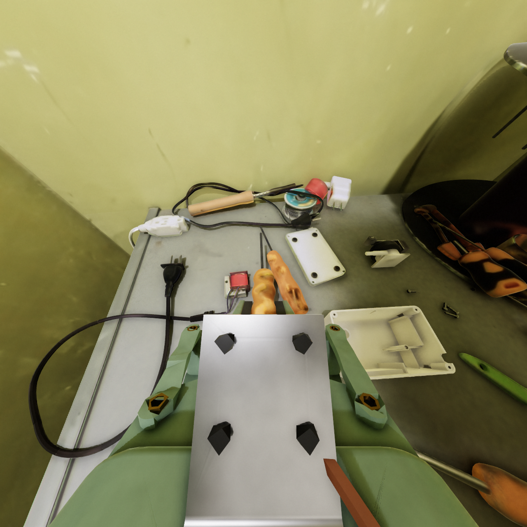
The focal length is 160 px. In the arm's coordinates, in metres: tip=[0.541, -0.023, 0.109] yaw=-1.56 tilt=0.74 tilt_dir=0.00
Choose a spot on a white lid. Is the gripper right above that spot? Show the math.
White lid: pixel (317, 260)
Where the gripper would land: (263, 321)
Gap right in the image ≈ 0.079 m
Gap up in the image ≈ 0.084 m
Image right, in the arm's axes = (cos(yaw), sin(yaw)) = (cos(-1.56), sin(-1.56)) = (0.011, -1.000)
Image up, in the arm's axes = (-sin(yaw), cos(yaw)) = (1.000, 0.011)
Move = gap right × image right + gap up × image up = 0.079 × (0.011, -1.000) + 0.084 × (1.000, 0.011) = (0.085, -0.078) m
New position = tip + move = (0.541, -0.023) + (0.085, -0.078) = (0.626, -0.101) m
Distance to move = √(0.085² + (-0.078)²) = 0.115 m
Lined up (within 0.02 m)? 0.115 ≥ 0.02, so no
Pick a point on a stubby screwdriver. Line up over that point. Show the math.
Stubby screwdriver: pixel (479, 260)
Where the gripper would land: (263, 321)
Gap right in the image ≈ 0.282 m
Gap up in the image ≈ 0.070 m
Image right, in the arm's axes = (cos(yaw), sin(yaw)) = (cos(-1.56), sin(-1.56)) = (0.011, -1.000)
Image up, in the arm's axes = (-sin(yaw), cos(yaw)) = (1.000, 0.011)
Move = gap right × image right + gap up × image up = 0.282 × (0.011, -1.000) + 0.070 × (1.000, 0.011) = (0.073, -0.281) m
New position = tip + move = (0.541, -0.023) + (0.073, -0.281) = (0.614, -0.304) m
Distance to move = √(0.073² + (-0.281)²) = 0.290 m
Lined up before moving (within 0.02 m)? 0.290 ≥ 0.02, so no
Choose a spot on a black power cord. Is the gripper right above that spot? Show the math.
Black power cord: pixel (170, 271)
Where the gripper would land: (263, 321)
Gap right in the image ≈ -0.120 m
Gap up in the image ≈ 0.059 m
Image right, in the arm's axes = (cos(yaw), sin(yaw)) = (cos(-1.56), sin(-1.56)) = (0.011, -1.000)
Image up, in the arm's axes = (-sin(yaw), cos(yaw)) = (1.000, 0.011)
Move = gap right × image right + gap up × image up = -0.120 × (0.011, -1.000) + 0.059 × (1.000, 0.011) = (0.058, 0.121) m
New position = tip + move = (0.541, -0.023) + (0.058, 0.121) = (0.599, 0.098) m
Distance to move = √(0.058² + 0.121²) = 0.134 m
Lined up (within 0.02 m)? 0.134 ≥ 0.02, so no
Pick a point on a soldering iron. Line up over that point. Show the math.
Soldering iron: pixel (228, 201)
Where the gripper would land: (263, 321)
Gap right in the image ≈ -0.060 m
Gap up in the image ≈ 0.199 m
Image right, in the arm's axes = (cos(yaw), sin(yaw)) = (cos(-1.56), sin(-1.56)) = (0.011, -1.000)
Image up, in the arm's axes = (-sin(yaw), cos(yaw)) = (1.000, 0.011)
Move = gap right × image right + gap up × image up = -0.060 × (0.011, -1.000) + 0.199 × (1.000, 0.011) = (0.198, 0.062) m
New position = tip + move = (0.541, -0.023) + (0.198, 0.062) = (0.739, 0.039) m
Distance to move = √(0.198² + 0.062²) = 0.207 m
Lined up before moving (within 0.02 m)? 0.207 ≥ 0.02, so no
